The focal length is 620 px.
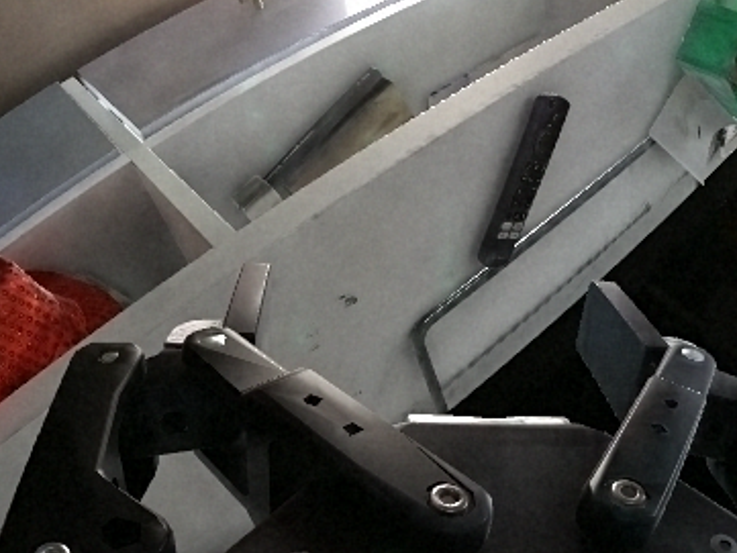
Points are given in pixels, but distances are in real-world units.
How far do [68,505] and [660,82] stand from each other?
0.67 m

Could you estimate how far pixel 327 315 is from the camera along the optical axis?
1.448ft

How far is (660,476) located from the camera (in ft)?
0.26

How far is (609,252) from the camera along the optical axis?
711 millimetres

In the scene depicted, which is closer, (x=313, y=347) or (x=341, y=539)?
(x=341, y=539)

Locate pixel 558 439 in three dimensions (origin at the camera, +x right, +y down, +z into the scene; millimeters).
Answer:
(32, 26, 96)

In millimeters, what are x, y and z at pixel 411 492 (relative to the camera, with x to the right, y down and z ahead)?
(6, 27, 74)

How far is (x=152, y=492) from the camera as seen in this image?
16.40 inches

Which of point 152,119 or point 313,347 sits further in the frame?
point 152,119

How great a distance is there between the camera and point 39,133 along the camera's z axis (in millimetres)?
571

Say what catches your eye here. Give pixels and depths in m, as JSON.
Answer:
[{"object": "black remote control", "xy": [531, 162], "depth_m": 0.477}, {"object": "white paper", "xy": [701, 113], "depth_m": 0.656}, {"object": "green box", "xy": [713, 33], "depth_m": 0.553}]

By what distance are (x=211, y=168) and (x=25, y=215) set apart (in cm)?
17.5

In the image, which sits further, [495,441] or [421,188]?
[421,188]

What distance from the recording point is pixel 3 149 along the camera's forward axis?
0.57 metres

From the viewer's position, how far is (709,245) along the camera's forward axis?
0.64 m

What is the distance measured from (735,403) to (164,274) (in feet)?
1.78

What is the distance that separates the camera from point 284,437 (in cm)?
8.8

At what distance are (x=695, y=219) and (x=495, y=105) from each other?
1.221 feet
